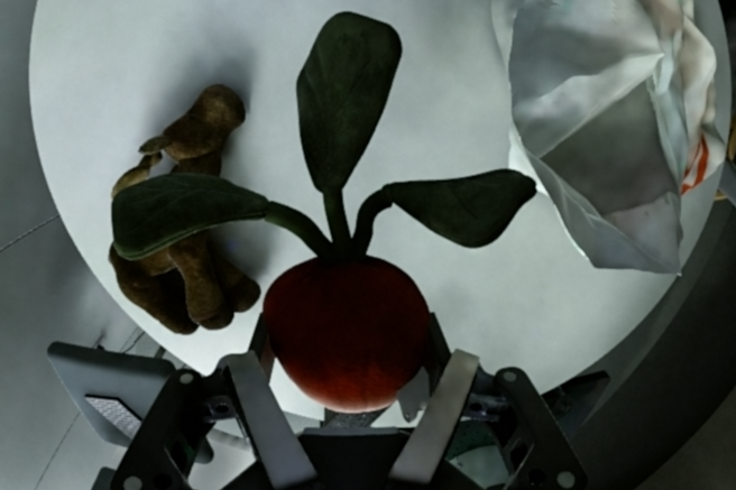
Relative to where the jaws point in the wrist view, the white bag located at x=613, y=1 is 0.206 metres up.
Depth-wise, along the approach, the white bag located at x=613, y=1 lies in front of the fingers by 0.060 metres.
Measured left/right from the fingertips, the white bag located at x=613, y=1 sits 0.193 metres right.
